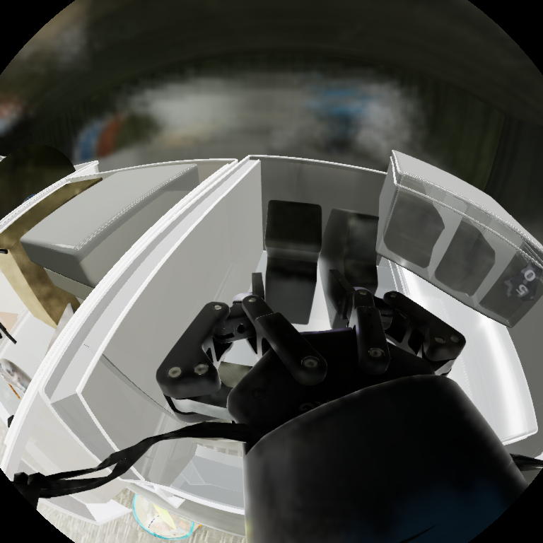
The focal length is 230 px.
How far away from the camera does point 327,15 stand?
0.07 m

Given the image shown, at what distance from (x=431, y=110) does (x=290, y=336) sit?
26.6 cm

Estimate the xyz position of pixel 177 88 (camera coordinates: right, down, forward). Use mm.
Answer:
(-115, -225, 204)

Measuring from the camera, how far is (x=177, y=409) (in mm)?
77

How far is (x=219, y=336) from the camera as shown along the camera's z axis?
0.12 metres

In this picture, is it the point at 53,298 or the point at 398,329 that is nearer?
the point at 398,329

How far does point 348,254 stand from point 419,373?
0.398 feet

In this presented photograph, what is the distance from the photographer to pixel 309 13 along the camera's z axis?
67mm

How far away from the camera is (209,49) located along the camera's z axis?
0.13m

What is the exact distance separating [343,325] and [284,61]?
0.27m

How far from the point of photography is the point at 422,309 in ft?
0.35

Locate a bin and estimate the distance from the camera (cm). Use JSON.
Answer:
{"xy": [92, 167], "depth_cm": 28.3}

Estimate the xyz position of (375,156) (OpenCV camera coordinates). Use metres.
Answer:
(0.115, -0.128, 0.217)

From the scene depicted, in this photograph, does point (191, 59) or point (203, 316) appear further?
point (191, 59)

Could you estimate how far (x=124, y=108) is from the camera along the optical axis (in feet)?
0.74

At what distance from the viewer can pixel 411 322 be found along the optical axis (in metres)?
0.11

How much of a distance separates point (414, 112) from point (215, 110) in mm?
224
